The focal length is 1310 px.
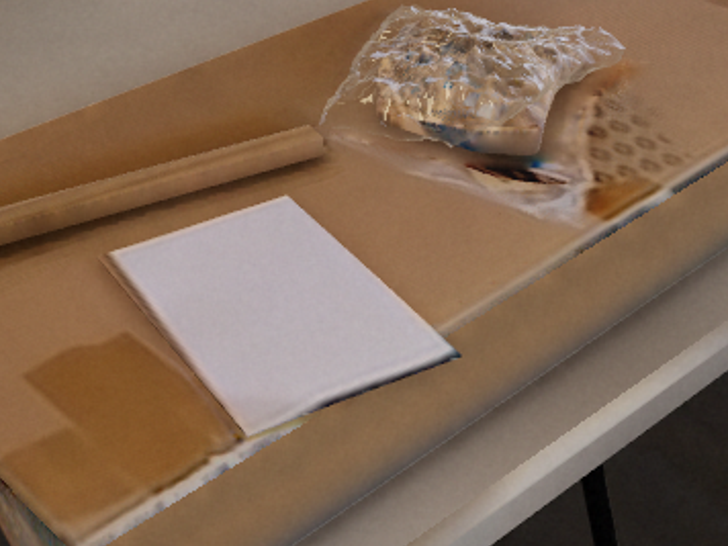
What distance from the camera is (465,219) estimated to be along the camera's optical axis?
0.694 m

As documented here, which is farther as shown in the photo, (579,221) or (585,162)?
(585,162)

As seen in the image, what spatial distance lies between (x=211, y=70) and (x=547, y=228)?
254 millimetres

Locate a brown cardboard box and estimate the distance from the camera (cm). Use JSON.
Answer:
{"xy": [679, 125], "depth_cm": 78.1}

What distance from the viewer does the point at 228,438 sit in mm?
552

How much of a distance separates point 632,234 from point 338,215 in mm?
160

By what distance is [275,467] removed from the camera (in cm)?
56.3

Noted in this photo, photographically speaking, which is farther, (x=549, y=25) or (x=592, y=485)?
(x=592, y=485)

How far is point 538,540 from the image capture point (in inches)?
63.05

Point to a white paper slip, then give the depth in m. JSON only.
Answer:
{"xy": [281, 301], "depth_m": 0.628}

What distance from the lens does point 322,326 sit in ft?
2.011

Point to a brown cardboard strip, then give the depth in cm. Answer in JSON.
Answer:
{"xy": [195, 176], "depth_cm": 70.3}

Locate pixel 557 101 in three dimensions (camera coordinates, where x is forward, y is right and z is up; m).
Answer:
(0.800, 0.118, 0.105)

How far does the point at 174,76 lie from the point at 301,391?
30.7cm

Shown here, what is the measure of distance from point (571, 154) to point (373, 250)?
151 millimetres

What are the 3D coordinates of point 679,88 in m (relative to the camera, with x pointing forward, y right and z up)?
(0.819, 0.199, 0.116)

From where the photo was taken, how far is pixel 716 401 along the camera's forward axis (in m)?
1.822

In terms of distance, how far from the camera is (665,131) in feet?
2.539

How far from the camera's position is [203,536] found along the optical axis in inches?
21.73

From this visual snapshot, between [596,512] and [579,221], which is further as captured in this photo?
[596,512]
